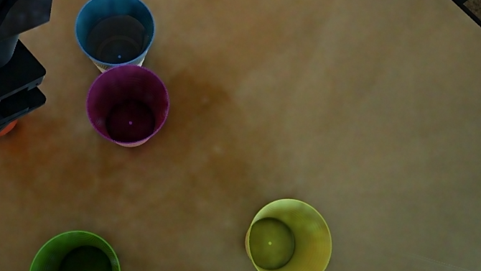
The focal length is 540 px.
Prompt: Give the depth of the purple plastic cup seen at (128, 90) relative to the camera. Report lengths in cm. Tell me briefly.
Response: Somewhere near 56.2 centimeters.

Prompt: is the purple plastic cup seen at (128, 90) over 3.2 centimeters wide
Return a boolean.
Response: true

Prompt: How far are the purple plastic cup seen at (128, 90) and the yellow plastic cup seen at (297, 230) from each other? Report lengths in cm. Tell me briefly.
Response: They're about 22.5 centimeters apart.

